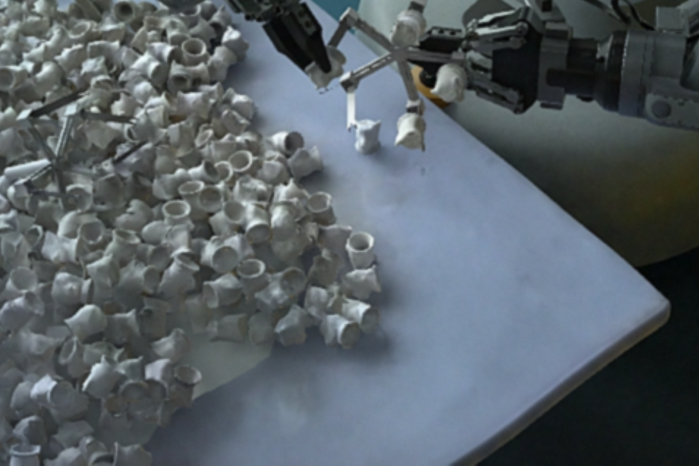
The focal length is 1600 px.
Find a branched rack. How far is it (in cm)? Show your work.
Location: (35, 175)
Opposite edges: (20, 197), (100, 89)
Span in the image = sqrt((100 - 20)^2 + (197 - 89)^2) = 134 px
Physical span: about 11.9 cm
Depth = focal length * physical span / span in the image = 1600 * 11.9 / 134 = 142.1 cm
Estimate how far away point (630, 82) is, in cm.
131.3
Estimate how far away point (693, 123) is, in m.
1.299
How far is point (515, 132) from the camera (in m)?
1.809
